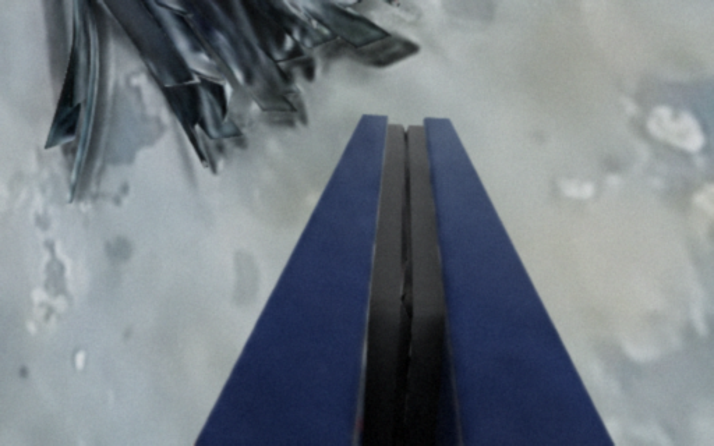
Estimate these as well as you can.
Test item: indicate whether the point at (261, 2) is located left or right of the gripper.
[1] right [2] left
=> 2
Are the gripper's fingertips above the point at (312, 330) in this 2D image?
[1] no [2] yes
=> 2
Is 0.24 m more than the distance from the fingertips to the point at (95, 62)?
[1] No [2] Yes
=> 2
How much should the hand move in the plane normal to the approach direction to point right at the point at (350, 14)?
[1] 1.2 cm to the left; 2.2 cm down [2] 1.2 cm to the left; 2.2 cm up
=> 2
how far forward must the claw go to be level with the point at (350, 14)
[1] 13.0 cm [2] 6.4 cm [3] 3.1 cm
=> 2
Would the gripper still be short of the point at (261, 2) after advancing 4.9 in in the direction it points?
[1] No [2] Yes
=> 1
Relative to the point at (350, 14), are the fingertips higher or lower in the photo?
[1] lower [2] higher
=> 1
